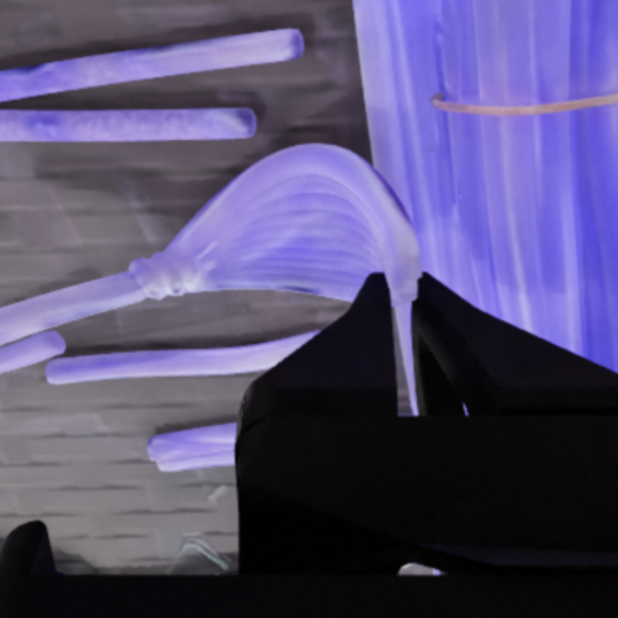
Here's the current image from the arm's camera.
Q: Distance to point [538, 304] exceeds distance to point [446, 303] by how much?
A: 32 mm
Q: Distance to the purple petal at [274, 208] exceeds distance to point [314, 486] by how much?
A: 96 mm
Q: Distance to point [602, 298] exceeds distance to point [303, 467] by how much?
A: 78 mm
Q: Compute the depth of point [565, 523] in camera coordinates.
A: 97 mm
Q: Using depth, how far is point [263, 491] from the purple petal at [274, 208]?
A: 106 mm
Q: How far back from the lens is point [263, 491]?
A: 100 mm
